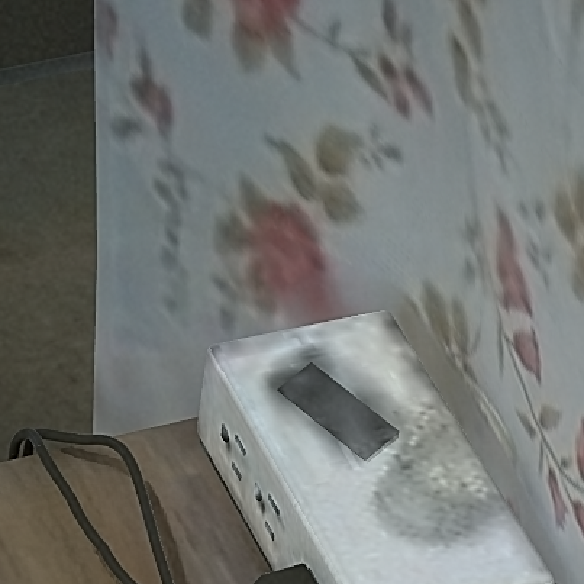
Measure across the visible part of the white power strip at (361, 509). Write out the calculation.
True size ≈ 8.1 cm
Edges: (266, 563), (473, 448)
Size in pixels = √((473 - 266)² + (563 - 448)²) = 237 px
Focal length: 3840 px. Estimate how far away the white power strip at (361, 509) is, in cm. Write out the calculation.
Depth = focal length × true size / size in pixels = 3840 × 8.1 / 237 = 131.2 cm
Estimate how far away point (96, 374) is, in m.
1.578
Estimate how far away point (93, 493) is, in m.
1.340
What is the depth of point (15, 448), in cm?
135.6
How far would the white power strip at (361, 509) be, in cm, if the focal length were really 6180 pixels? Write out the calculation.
Depth = focal length × true size / size in pixels = 6180 × 8.1 / 237 = 211.2 cm
